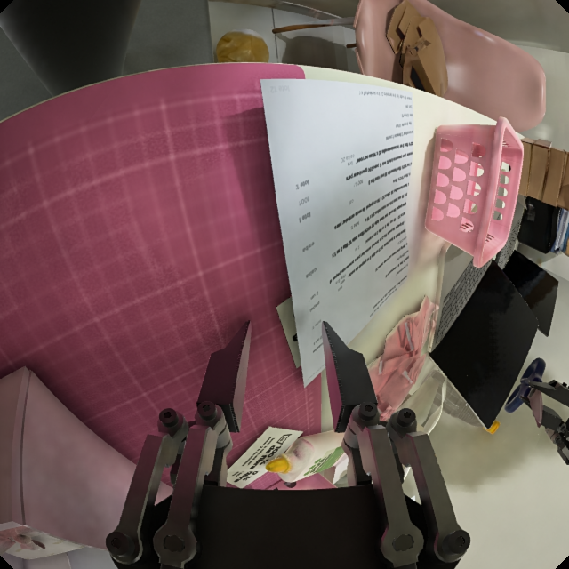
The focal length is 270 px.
**hey which is further back, the small pink basket at (457,172) or the brown cardboard at (417,31)**
brown cardboard

**I want to know how far pixel (484,357) is from the camera. I need it in m. Just the number.**
0.406

**At what distance from the camera does the laptop at (490,320) appear (m)? Just the number.**
0.435

**Please report how much more distance separates the camera from pixel (506,223) than from the white card at (271,446). I need it in m. Just the number.**
0.034

**Give me the depth of the white printed sheet at (353,147). I need it in m. Just the number.**
0.124

**From pixel (418,228), how far is the brown cardboard at (417,31) (m)? Just the number.**
0.694

**How distant is the small pink basket at (457,172) from the laptop at (490,320) (m)? Just the number.**
0.365

**does pixel (462,304) sit further than 1 metre away from the lens**
Nope.

